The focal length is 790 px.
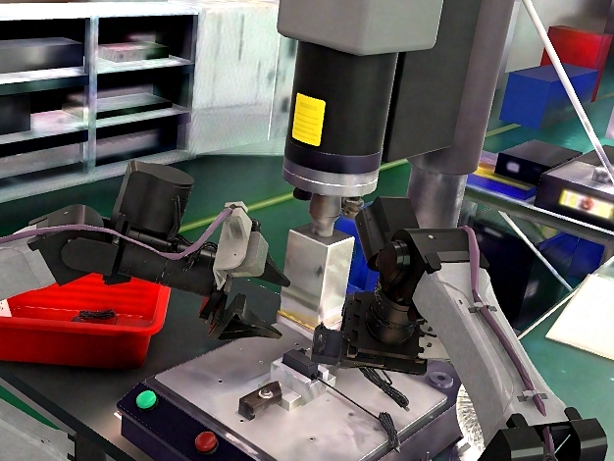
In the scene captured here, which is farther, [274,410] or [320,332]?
[274,410]

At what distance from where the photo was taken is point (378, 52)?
3.310 feet

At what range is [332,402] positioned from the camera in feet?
4.11

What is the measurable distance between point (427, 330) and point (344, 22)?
388 mm

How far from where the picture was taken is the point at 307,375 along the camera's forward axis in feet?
4.04

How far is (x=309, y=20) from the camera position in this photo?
101.9cm

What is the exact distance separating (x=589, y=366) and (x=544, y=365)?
101mm

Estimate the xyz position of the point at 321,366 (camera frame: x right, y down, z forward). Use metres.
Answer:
(0.023, 0.217, 1.266)

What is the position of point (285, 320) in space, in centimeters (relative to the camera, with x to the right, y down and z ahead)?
(-3.2, 13.8, 122.0)

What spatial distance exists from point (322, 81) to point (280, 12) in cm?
10.9

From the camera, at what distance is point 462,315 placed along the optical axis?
0.71 m

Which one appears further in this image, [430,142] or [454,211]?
[454,211]

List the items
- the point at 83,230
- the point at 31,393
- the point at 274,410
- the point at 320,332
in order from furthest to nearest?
the point at 31,393 → the point at 274,410 → the point at 320,332 → the point at 83,230

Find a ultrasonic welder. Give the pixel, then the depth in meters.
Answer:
(350,139), 1.061 meters

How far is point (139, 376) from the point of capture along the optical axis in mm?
1412

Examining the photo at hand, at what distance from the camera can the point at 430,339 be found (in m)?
0.91

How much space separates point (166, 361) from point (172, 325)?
13.8 centimetres

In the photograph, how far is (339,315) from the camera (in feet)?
4.02
